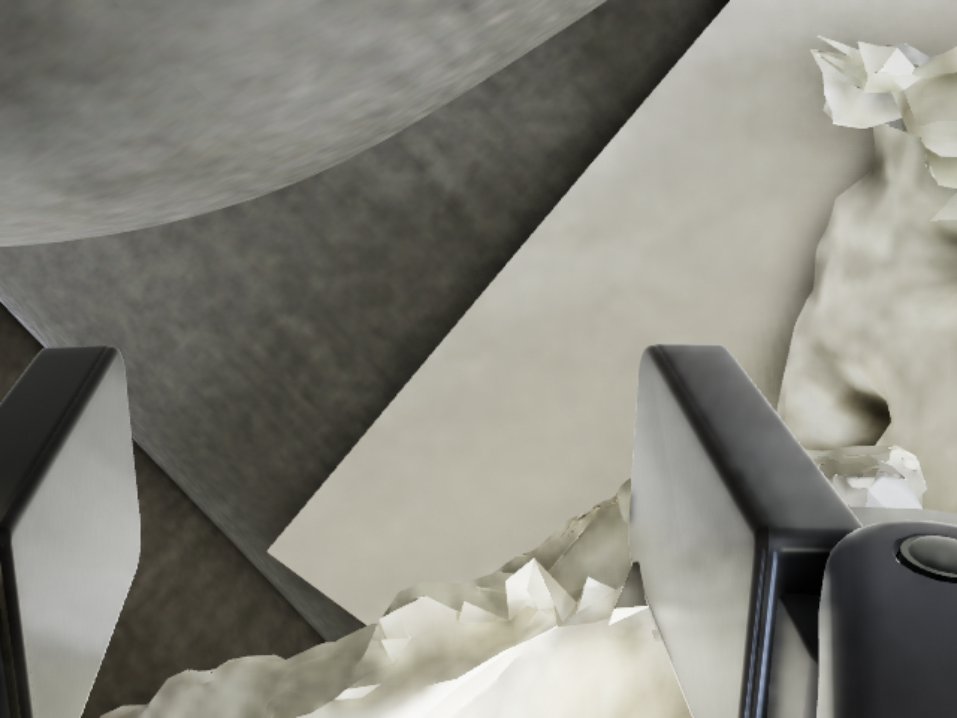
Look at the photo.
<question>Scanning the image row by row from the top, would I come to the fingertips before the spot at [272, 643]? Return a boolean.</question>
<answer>True</answer>
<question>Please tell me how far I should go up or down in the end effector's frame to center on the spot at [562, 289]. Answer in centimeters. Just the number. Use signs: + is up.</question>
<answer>-1.1</answer>
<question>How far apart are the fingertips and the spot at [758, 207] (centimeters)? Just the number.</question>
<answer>9.4</answer>
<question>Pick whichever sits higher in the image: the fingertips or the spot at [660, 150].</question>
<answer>The spot at [660, 150]</answer>
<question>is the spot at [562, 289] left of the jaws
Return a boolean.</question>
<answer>False</answer>
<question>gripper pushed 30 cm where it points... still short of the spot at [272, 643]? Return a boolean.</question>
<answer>False</answer>
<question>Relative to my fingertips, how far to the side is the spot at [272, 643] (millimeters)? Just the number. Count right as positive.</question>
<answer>-24</answer>
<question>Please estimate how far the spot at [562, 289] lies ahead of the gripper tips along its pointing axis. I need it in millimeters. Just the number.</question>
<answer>79</answer>
